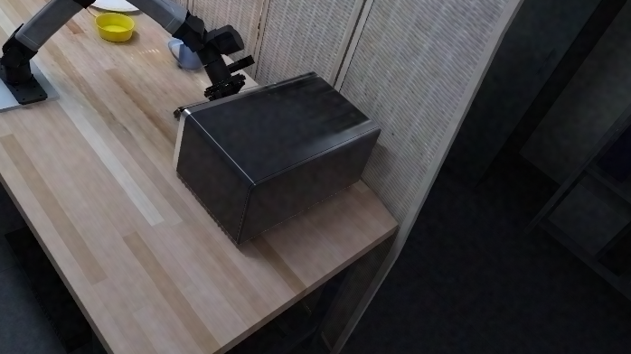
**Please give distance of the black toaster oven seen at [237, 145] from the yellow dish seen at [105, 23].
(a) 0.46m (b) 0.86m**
b

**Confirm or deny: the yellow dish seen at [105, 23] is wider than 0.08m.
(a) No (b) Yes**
b

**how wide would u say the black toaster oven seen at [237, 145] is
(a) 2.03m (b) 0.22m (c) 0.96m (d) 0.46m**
d

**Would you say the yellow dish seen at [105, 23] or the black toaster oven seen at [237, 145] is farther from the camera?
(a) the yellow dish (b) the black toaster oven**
a

